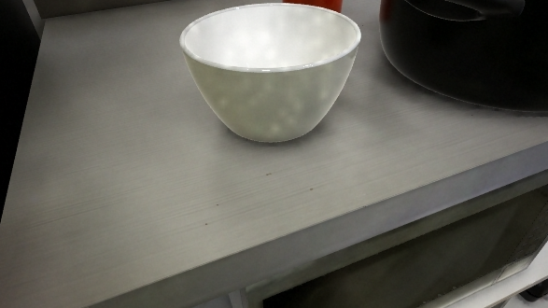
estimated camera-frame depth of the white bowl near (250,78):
22 cm.
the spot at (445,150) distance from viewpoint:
27 cm.
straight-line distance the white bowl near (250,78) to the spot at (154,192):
10 cm.
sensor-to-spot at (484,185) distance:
28 cm.
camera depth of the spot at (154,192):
24 cm.
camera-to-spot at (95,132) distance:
30 cm.
